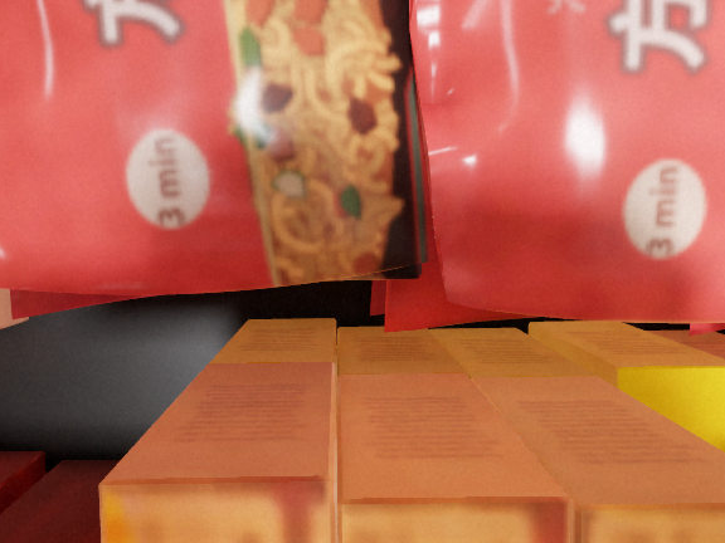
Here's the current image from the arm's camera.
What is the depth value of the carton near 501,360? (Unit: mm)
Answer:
268 millimeters
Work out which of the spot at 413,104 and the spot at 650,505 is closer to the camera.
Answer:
the spot at 650,505
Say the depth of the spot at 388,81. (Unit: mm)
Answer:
206 millimeters
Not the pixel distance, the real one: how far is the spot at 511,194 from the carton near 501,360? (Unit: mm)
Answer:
86 millimeters
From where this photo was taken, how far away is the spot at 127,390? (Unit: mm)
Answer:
343 millimeters
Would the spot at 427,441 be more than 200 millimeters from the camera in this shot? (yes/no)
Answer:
no
